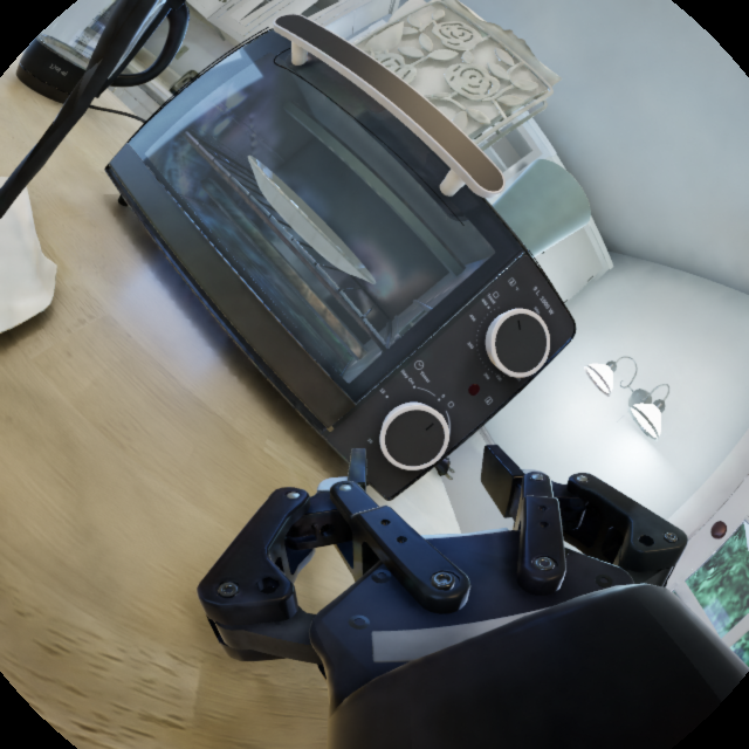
In the gripper frame, what is the left/right and up/down move toward pixel (187, 227)? (in inches) left 6.0; up 5.5
What's the lateral misalignment of the napkin holder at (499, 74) relative to the jaws? (in inches) right 3.4
Depth to the black toaster oven at (345, 273), please. (in inches) 7.7
Tell me the horizontal and vertical moves to align the end effector with the black toaster oven at (345, 273). (in inches) left 1.7; up 4.0
Which side of the fingers is pixel (151, 346) on, and how far over? (in inches) left 6.0
Along the hand's own axes, what displacement gets it to pixel (410, 435)? (in inches) left 0.1; up 0.1; forward 1.2
How big a vertical shift, in the tool frame, aims the gripper at the napkin holder? (in inches) up 11.8
